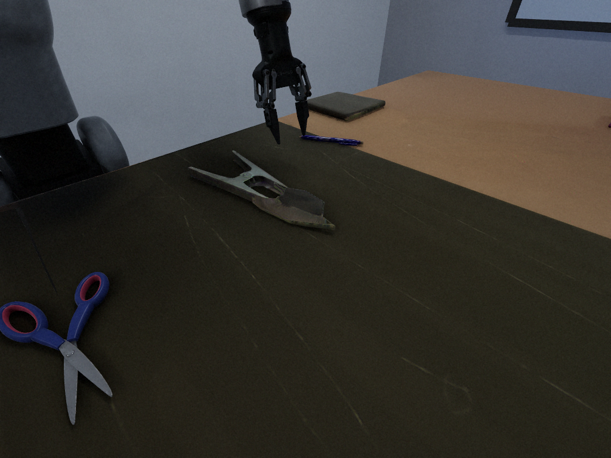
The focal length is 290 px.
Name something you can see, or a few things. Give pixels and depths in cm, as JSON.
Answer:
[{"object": "blue pen", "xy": [342, 141], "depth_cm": 67.3}, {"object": "metal spring clamp", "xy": [304, 209], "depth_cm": 44.2}, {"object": "blue handled scissors", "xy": [80, 317], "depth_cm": 29.9}, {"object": "dark square slab", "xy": [351, 106], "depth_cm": 84.2}]

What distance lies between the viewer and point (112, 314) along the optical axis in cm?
31.6

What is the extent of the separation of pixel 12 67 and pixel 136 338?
508 mm

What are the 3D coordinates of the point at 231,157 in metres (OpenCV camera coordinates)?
(-0.159, -0.155, 0.621)

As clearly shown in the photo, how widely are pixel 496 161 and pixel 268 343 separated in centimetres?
60.6

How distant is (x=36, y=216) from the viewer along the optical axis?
453 millimetres

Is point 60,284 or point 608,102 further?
point 608,102

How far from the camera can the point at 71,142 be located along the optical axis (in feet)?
1.925

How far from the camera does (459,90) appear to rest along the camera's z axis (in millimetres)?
1069

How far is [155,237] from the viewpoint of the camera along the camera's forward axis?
1.363ft

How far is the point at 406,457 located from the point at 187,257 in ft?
1.040

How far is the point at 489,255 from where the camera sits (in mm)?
390

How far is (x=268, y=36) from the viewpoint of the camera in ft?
1.436

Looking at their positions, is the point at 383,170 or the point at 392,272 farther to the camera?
the point at 383,170

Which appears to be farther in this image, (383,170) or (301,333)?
(383,170)

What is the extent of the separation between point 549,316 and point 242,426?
0.336m

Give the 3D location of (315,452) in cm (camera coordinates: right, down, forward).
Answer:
(0.8, 17.2, 22.2)

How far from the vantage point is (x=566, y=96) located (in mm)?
1013
